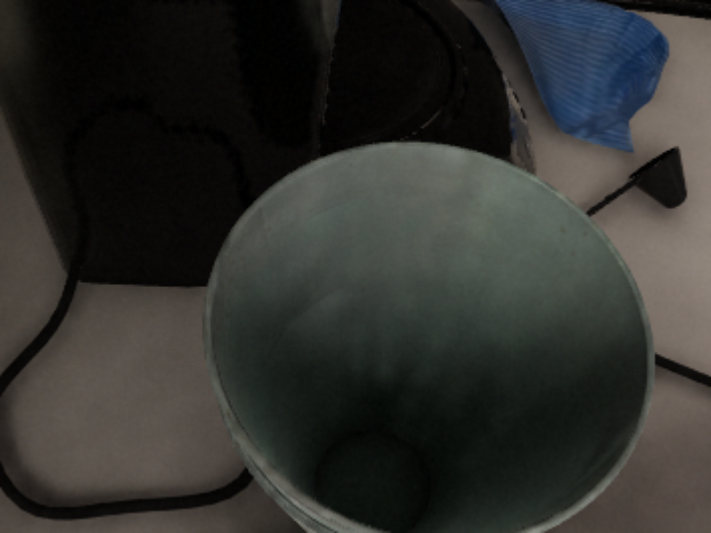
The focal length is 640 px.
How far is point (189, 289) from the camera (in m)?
0.276
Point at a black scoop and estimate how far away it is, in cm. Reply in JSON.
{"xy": [661, 177], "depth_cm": 33.6}
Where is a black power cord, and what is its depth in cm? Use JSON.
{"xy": [195, 499], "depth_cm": 22.5}
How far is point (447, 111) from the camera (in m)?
0.284
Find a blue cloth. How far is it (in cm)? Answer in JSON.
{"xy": [591, 79], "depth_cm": 39.7}
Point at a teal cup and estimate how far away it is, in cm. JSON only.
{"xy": [341, 299], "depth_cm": 17.6}
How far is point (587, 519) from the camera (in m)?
0.254
